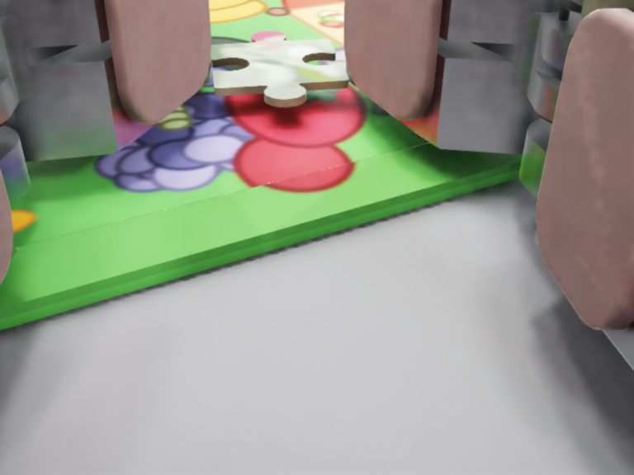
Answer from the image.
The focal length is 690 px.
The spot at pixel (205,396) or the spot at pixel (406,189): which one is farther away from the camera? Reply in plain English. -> Of the spot at pixel (205,396) and the spot at pixel (406,189), the more remote from the camera is the spot at pixel (406,189).
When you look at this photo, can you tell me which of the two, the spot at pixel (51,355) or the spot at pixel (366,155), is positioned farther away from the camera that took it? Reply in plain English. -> In terms of distance to the camera, between the spot at pixel (51,355) and the spot at pixel (366,155) the larger belongs to the spot at pixel (366,155).
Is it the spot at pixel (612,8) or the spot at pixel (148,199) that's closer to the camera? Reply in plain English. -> Of the spot at pixel (612,8) and the spot at pixel (148,199), the one in front from the camera's view is the spot at pixel (612,8).
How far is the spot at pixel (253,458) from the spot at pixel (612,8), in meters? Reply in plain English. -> The actual distance between the spot at pixel (253,458) and the spot at pixel (612,8) is close to 0.060 m.
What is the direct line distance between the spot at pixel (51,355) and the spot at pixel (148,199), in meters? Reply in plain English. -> The Euclidean distance from the spot at pixel (51,355) to the spot at pixel (148,199) measures 0.034 m.
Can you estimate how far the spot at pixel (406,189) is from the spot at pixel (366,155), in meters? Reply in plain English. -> The distance of the spot at pixel (366,155) from the spot at pixel (406,189) is about 0.016 m.
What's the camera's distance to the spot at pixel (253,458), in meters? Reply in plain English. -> From where the picture was taken, the spot at pixel (253,458) is about 0.077 m away.
